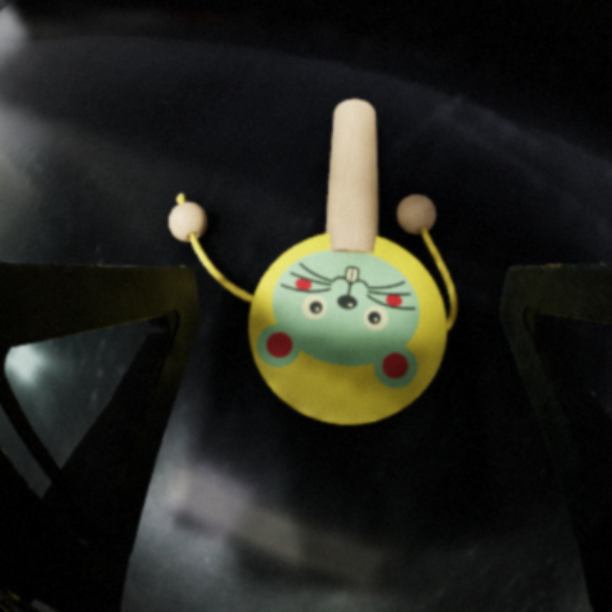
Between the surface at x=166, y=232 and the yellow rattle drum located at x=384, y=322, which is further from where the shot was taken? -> the surface at x=166, y=232
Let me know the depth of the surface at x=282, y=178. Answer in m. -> 0.112 meters
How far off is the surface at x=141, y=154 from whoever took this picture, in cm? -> 12.1 centimeters
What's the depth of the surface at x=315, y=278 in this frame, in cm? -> 8.7 centimeters
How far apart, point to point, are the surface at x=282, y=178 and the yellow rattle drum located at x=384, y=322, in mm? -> 62 millimeters
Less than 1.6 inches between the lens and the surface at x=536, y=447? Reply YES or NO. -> NO
